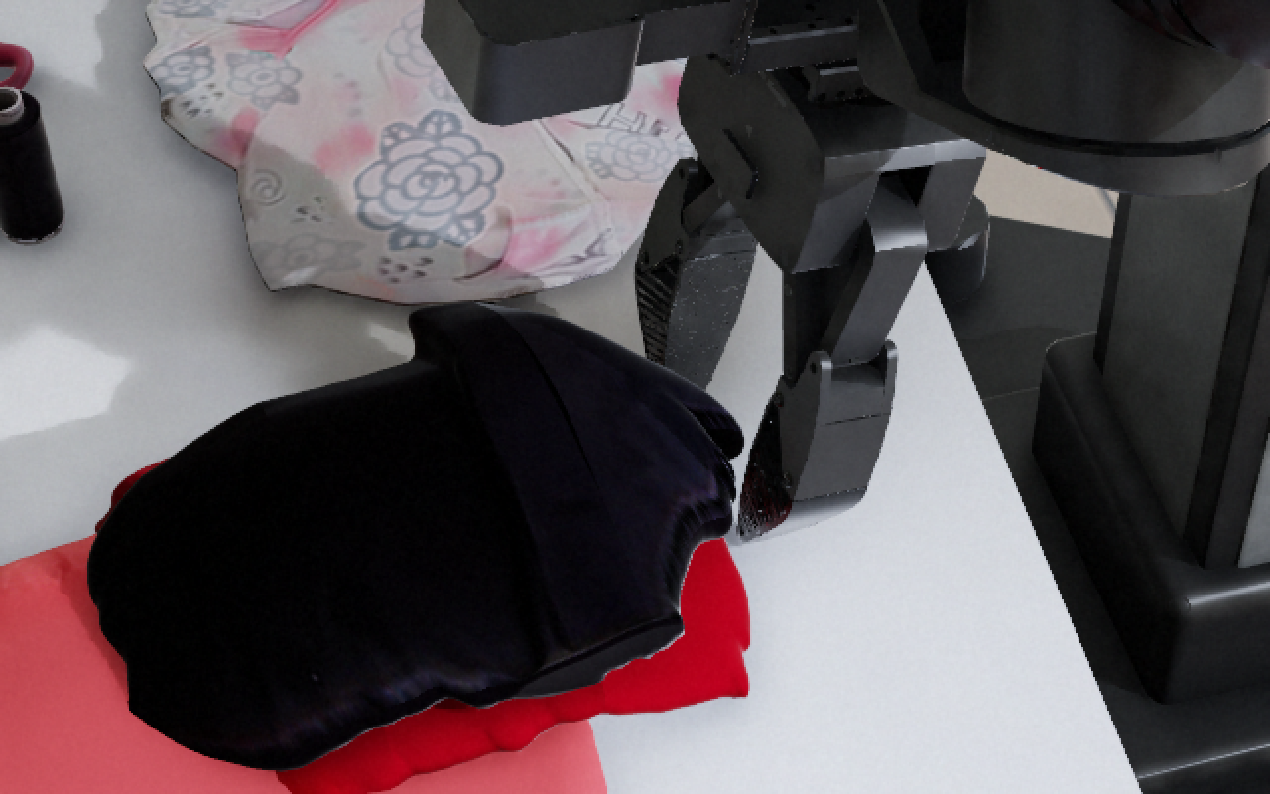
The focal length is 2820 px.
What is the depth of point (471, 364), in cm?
84.6
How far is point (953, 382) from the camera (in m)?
0.943
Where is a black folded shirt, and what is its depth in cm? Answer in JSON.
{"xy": [481, 552], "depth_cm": 81.5}
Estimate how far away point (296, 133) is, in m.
1.008
